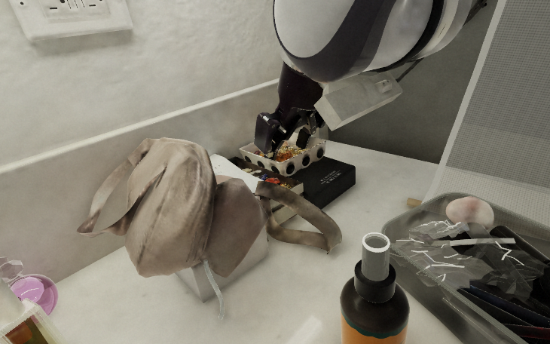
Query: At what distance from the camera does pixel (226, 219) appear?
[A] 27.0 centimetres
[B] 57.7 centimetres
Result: [A]
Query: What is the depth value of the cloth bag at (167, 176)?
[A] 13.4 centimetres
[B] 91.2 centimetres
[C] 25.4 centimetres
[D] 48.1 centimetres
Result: [C]
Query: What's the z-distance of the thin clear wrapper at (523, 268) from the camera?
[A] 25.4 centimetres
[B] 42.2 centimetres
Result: [A]
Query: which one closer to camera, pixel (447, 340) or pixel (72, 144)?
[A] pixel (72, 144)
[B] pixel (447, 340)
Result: [B]
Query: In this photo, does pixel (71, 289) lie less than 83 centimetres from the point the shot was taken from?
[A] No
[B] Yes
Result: [B]
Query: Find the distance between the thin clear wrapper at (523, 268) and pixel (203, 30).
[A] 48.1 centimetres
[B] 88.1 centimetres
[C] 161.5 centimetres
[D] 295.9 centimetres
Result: [A]
